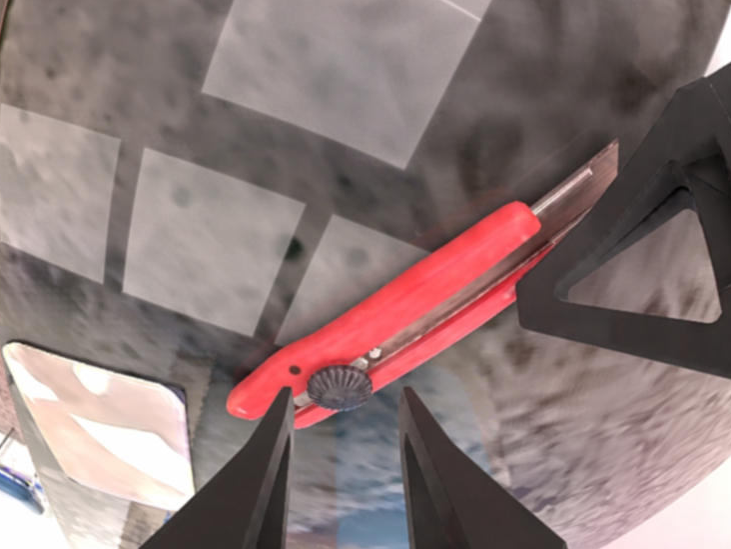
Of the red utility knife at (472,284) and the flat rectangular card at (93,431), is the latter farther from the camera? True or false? True
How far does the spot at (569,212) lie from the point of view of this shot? 10.8cm
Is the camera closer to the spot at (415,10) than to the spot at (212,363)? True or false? True
